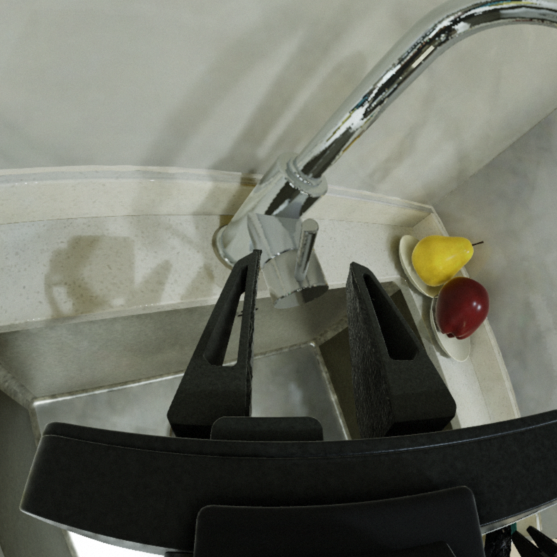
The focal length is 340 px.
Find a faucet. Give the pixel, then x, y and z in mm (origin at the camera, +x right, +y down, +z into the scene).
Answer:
(287,285), at (6, 5, 229)

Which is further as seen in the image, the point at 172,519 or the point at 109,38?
the point at 109,38

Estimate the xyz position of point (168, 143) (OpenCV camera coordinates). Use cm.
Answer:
(-8.0, -10.2, 22.8)

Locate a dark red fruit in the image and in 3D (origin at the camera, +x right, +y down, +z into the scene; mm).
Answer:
(451, 311), at (228, 40, 399)

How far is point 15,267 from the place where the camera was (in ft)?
0.631

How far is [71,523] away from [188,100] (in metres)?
0.230

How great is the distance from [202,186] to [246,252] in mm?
67

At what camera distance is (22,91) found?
0.133 metres

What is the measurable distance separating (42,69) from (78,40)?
0.027m

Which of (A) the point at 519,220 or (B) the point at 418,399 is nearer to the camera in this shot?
(B) the point at 418,399

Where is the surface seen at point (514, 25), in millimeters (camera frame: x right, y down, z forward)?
(212, -227, 186)

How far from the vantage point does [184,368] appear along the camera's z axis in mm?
422

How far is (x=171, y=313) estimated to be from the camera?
0.272 m

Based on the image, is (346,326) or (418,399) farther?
(346,326)

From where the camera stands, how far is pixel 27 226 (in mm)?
210

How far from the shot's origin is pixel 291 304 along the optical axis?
0.255 m

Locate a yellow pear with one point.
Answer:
(433, 254)

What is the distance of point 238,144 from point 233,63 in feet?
0.258

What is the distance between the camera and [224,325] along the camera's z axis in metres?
0.095

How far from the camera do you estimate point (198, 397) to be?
0.065 metres
